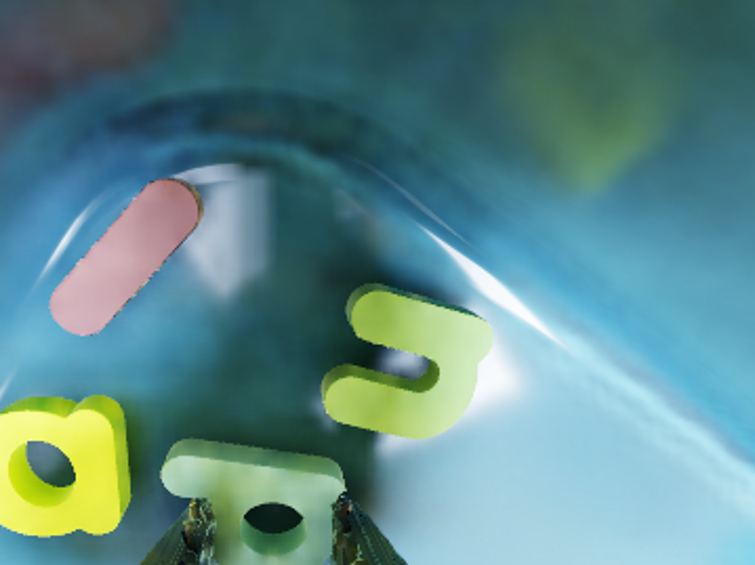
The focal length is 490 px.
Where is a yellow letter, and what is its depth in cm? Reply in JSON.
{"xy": [57, 423], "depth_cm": 8.0}
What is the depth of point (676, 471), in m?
0.097
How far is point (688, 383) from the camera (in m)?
0.088
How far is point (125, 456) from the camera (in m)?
0.088
